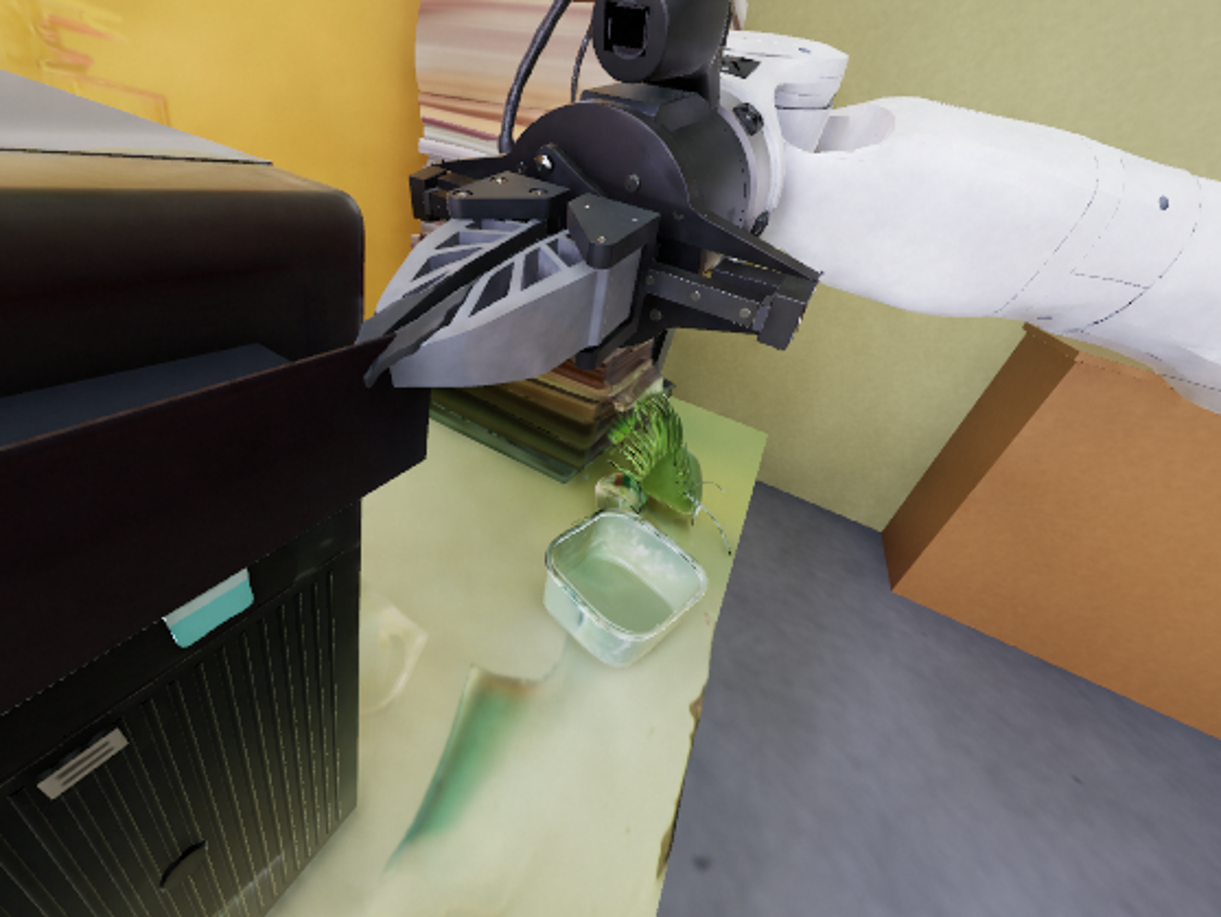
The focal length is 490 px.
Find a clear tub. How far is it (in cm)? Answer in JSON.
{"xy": [602, 556], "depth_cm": 58.2}
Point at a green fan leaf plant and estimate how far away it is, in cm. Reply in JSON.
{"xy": [664, 478], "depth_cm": 63.5}
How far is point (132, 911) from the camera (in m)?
0.180
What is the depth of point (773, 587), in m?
1.725
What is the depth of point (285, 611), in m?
0.187
